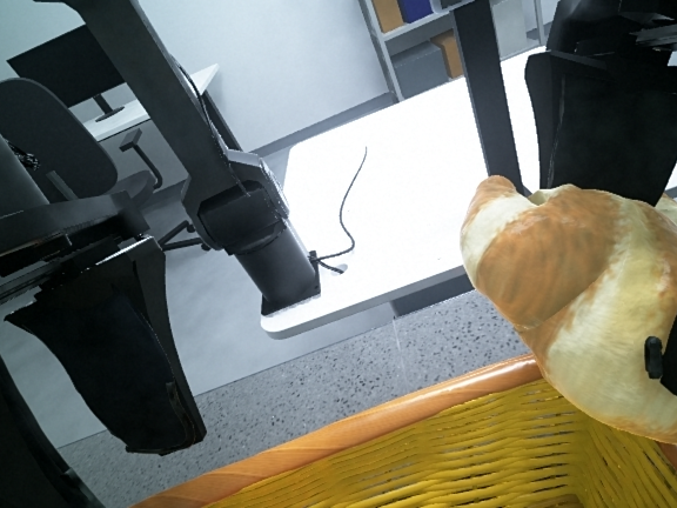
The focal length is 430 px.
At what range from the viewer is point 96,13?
1.219 ft

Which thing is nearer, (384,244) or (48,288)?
(48,288)

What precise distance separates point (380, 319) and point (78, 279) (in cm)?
144.1

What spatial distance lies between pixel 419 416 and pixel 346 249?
39.5 cm

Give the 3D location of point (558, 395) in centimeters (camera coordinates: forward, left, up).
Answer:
(17.6, -9.5, -6.1)

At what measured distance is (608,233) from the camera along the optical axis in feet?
0.31

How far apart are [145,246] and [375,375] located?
0.18 metres

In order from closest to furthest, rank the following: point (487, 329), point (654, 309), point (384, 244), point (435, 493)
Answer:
point (654, 309) → point (435, 493) → point (487, 329) → point (384, 244)

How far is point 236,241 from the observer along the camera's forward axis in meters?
0.50

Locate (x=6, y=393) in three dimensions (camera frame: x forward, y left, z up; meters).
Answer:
(0.109, 0.077, -0.033)

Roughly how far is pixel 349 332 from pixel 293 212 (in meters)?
0.88

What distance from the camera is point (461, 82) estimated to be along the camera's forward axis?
1.02m

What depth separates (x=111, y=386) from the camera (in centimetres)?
16.7

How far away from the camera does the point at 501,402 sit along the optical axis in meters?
0.18

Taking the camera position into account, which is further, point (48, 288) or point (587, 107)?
point (48, 288)

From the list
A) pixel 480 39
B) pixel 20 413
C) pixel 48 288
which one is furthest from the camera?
pixel 480 39

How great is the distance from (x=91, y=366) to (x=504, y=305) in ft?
0.48

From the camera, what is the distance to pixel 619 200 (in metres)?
0.10

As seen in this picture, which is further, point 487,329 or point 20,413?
point 487,329

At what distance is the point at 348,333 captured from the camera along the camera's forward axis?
1570 mm

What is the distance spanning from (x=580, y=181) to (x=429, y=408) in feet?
0.37

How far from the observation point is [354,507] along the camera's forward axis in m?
0.21

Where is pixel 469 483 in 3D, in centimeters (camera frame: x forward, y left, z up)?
(19.3, -6.1, -10.6)
